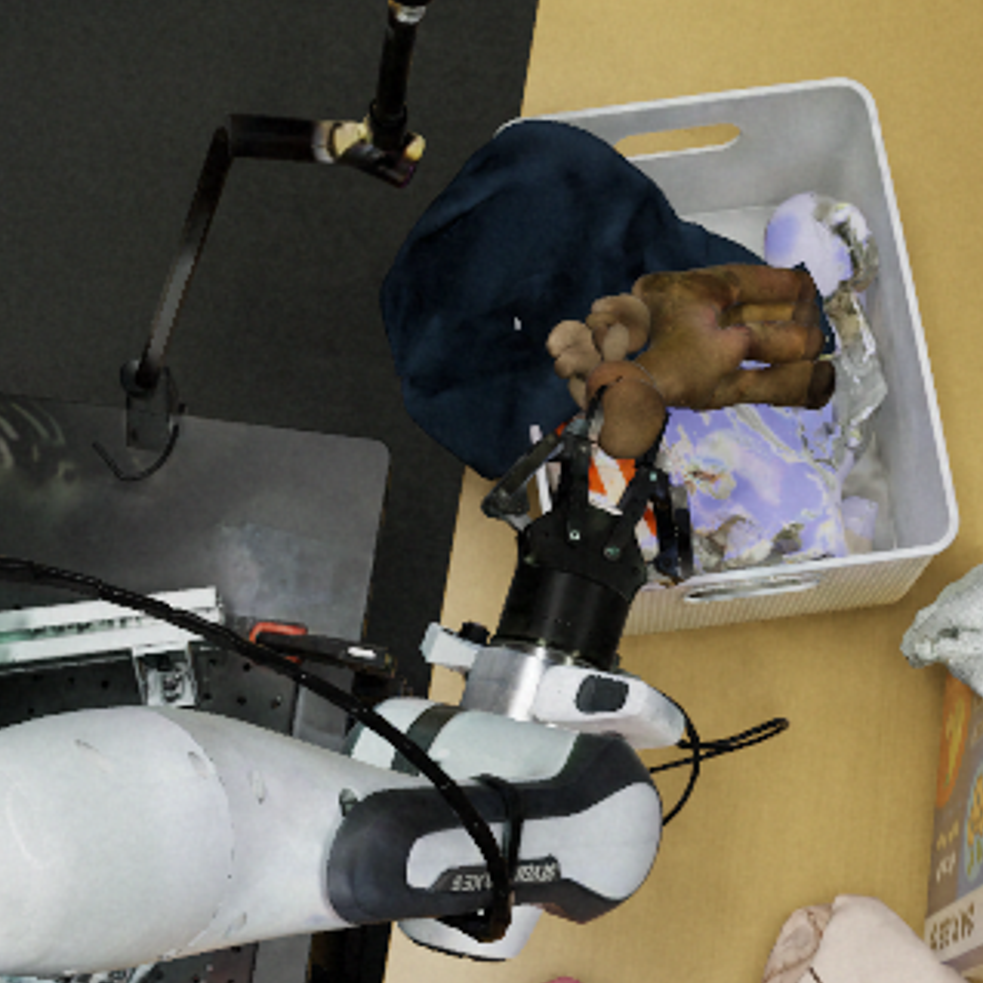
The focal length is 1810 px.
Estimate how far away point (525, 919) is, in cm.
104.4
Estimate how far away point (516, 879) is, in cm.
86.5
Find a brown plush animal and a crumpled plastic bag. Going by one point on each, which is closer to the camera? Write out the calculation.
Brown plush animal: pixel (781, 331), depth ~ 119.5 cm
Crumpled plastic bag: pixel (861, 395), depth ~ 133.6 cm
Depths: 119.5 < 133.6
Closer to the camera: brown plush animal
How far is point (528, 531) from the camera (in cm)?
109.5
